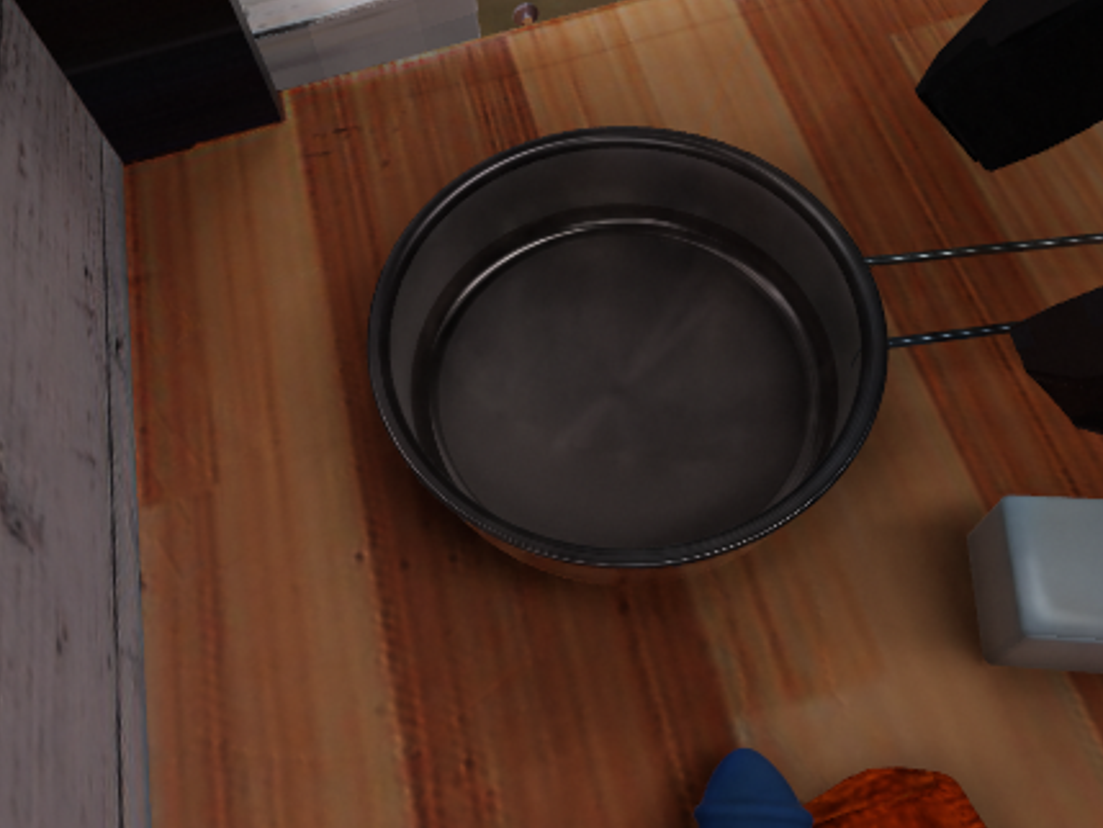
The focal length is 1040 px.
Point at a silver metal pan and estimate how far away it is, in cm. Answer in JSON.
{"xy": [530, 338], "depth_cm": 23.6}
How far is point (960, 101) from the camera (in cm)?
16.8
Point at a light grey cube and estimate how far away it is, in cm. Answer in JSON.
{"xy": [1024, 551], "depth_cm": 17.5}
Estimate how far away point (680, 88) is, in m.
0.266
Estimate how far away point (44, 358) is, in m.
0.203
